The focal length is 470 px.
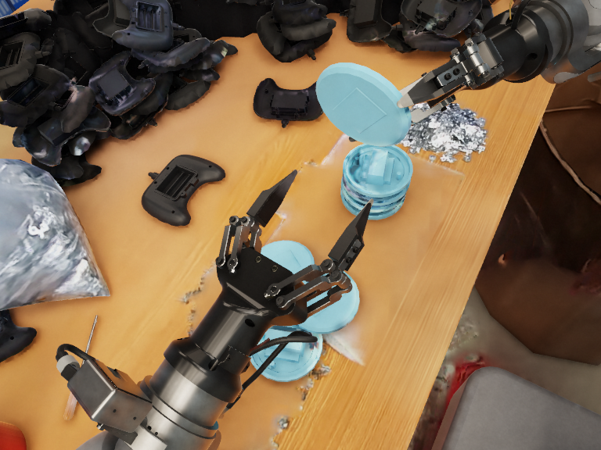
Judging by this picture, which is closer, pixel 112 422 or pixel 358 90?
pixel 112 422

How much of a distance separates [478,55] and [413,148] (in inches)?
13.18

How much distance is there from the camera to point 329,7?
881 millimetres

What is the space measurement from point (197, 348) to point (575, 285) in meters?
0.882

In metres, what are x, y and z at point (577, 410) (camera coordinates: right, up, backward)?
(0.539, -0.363, -0.929)

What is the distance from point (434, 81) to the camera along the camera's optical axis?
0.370 metres

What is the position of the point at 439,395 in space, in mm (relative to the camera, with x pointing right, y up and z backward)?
(355, -439, -1206)

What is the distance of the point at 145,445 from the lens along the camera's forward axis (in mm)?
319

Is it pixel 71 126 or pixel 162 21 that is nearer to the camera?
pixel 71 126

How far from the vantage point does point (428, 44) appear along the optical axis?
30.63 inches

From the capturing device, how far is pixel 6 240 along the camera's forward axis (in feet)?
1.786

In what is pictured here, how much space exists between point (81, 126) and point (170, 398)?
0.517 m

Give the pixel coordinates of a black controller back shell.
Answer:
[163, 195]

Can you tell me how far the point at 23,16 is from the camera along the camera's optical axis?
2.453 feet

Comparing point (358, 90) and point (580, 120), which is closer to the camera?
point (358, 90)

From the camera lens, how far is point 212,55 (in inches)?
30.96

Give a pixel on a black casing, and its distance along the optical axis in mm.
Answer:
[5, 30], 715 mm

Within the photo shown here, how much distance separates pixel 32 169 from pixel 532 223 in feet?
3.018

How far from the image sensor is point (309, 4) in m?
0.785
